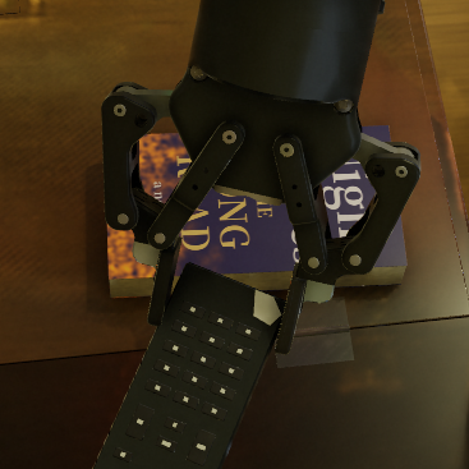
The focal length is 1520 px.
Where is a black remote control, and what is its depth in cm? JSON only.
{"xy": [211, 323], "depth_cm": 68.5}
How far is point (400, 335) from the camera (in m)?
0.992
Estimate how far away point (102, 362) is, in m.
0.969
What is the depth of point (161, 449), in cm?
66.1
